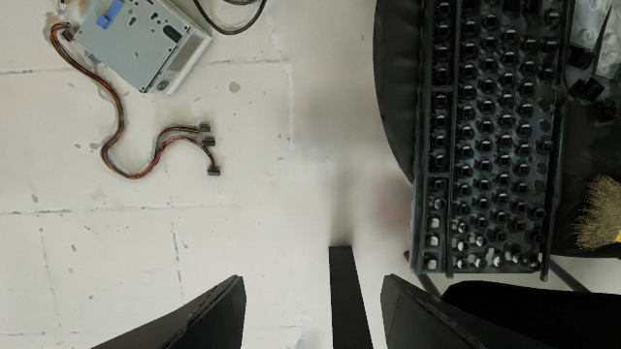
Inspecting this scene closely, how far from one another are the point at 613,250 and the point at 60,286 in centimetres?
107.1

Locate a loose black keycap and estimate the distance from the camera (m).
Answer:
(583, 58), 0.367 m

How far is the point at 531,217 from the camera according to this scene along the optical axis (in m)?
0.399

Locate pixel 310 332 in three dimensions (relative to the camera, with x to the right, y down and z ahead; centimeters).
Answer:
(-0.1, 37.3, 93.1)

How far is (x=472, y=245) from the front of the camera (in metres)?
0.405

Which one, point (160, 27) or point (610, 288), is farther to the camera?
point (610, 288)

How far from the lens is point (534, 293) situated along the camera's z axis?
48.0 cm

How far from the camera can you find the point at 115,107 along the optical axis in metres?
0.859

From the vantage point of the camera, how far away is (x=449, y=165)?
15.10 inches

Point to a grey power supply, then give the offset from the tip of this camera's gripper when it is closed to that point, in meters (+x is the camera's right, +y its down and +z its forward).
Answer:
(162, 51), offset (-0.261, -0.243, 0.584)

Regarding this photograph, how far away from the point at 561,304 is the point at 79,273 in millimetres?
968

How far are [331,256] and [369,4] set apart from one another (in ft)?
1.716

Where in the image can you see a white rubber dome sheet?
[590, 25]

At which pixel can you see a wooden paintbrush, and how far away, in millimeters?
(602, 214), 385 millimeters

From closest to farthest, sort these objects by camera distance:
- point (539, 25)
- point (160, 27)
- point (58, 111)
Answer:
point (539, 25) → point (160, 27) → point (58, 111)

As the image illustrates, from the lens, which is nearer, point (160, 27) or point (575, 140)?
point (575, 140)

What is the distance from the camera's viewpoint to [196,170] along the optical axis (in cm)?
87.6

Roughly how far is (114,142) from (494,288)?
0.785 m

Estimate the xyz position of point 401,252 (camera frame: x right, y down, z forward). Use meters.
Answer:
(0.204, 0.176, 0.887)

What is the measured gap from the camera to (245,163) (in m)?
0.868

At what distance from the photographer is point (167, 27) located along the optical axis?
0.688 metres
